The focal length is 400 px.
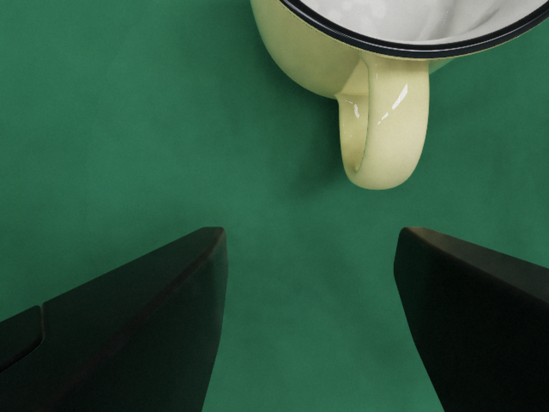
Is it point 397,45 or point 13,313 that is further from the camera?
point 13,313

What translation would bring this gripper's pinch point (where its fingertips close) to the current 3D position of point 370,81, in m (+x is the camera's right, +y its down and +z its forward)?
(0.019, -0.040, 0.032)

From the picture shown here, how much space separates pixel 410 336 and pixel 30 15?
0.720 feet

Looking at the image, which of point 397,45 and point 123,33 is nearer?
point 397,45

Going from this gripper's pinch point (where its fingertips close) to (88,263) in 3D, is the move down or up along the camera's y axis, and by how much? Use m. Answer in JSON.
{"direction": "down", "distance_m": 0.020}

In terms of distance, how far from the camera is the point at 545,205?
17.9 cm

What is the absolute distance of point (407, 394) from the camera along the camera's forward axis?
18.6 centimetres

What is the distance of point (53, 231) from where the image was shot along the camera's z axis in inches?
7.14

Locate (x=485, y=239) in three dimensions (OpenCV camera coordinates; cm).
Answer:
(9.7, 1.5, 18.2)

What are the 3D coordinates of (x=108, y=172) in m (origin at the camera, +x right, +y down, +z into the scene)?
(-0.074, -0.015, 0.177)

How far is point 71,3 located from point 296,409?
20.8 cm

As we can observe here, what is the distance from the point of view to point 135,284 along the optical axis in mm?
42

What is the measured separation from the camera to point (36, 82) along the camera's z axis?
0.563 ft

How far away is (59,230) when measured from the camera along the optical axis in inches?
7.13

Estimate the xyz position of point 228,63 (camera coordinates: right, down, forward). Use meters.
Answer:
(-0.020, -0.063, 0.176)

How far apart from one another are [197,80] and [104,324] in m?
0.159

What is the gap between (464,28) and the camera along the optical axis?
14.1 cm

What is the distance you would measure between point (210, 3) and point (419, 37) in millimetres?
90

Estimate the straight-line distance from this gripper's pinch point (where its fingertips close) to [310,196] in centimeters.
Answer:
10.8

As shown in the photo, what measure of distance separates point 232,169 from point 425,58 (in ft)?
0.340

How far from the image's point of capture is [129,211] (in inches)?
7.07

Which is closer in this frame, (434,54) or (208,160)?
(434,54)

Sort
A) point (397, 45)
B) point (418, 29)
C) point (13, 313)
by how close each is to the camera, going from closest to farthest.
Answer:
point (397, 45)
point (418, 29)
point (13, 313)

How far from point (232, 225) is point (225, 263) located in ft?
0.355

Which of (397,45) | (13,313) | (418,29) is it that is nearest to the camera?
(397,45)

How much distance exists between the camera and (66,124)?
0.174 m

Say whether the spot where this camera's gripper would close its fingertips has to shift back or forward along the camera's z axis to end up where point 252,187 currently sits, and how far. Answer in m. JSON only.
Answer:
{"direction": "forward", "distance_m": 0.105}
